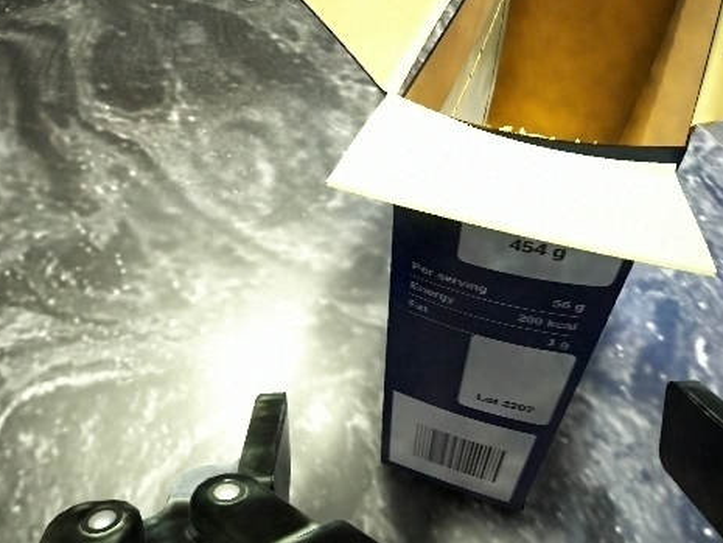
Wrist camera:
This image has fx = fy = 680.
Check which of the blue open cardboard box seen at (527, 165) and point (104, 282) is farther from the camera.
[a] point (104, 282)
[b] the blue open cardboard box seen at (527, 165)
-> a
distance camera point (373, 263)
[a] 454 millimetres
[b] 249 millimetres
-> b
From the viewpoint of this shot, is point (558, 193) under 100 millimetres away?
[a] Yes
[b] No
-> a
From where this photo was taken, how far away is point (207, 91)?
[a] 1392 millimetres
[b] 317 millimetres
[c] 664 millimetres
-> b
Which sits closer to the camera, point (590, 274) or point (419, 190), in this frame?
[a] point (419, 190)
[b] point (590, 274)
-> a
how far is it point (299, 526) to the blue open cardboard box seen at (527, 165)
[a] 61 millimetres
[b] 93 millimetres
[c] 26 millimetres
[d] 40 millimetres
-> a
How far is point (207, 91) away from point (590, 274)?
[a] 153 millimetres
[b] 246 millimetres
[c] 397 millimetres
-> b
